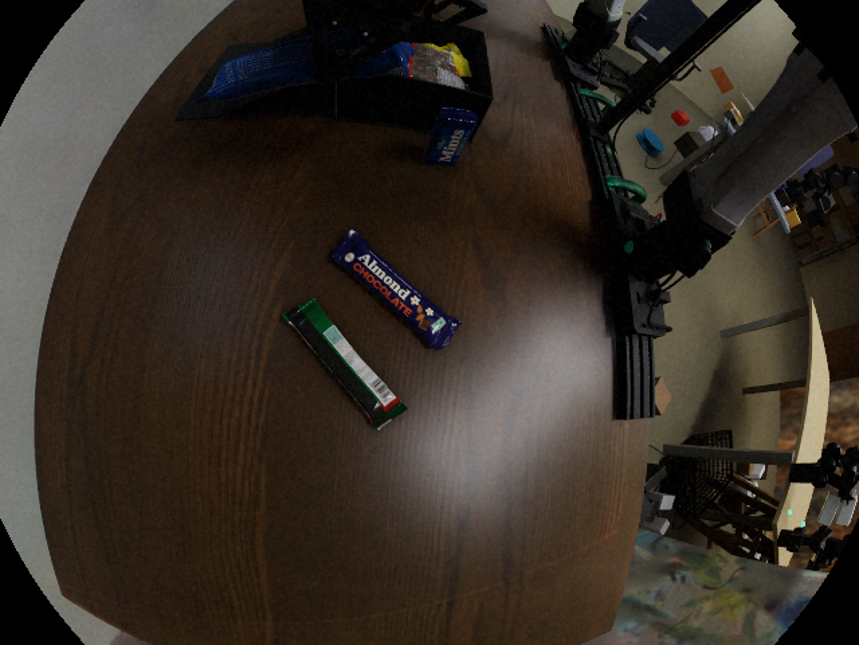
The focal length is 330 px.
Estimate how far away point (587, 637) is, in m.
0.268
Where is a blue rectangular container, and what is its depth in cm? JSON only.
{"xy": [454, 120], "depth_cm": 28.3}
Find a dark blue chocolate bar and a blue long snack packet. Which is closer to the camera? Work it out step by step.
Dark blue chocolate bar: pixel (399, 289), depth ≈ 29.7 cm
Blue long snack packet: pixel (262, 67), depth ≈ 16.5 cm
Depths: 16.5 < 29.7
Closer to the camera: blue long snack packet
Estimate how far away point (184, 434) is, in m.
0.233
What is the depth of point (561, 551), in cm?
29.2
